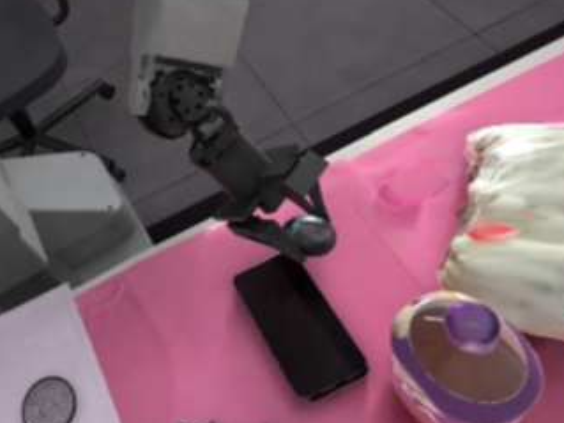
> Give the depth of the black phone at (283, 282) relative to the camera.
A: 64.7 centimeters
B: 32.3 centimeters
A
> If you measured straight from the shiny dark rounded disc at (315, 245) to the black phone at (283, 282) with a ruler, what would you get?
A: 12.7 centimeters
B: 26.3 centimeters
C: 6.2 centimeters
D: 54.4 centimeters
C
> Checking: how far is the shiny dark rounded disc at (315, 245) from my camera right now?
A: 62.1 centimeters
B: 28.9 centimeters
A
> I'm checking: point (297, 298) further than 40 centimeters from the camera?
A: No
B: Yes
B
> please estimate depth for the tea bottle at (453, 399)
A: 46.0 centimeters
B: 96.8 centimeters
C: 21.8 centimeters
A
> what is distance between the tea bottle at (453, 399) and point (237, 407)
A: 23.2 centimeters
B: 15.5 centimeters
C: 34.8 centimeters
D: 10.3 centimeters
A
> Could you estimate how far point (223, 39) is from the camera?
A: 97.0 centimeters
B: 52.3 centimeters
B
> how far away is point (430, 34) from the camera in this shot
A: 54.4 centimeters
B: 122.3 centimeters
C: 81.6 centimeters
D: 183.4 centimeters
D
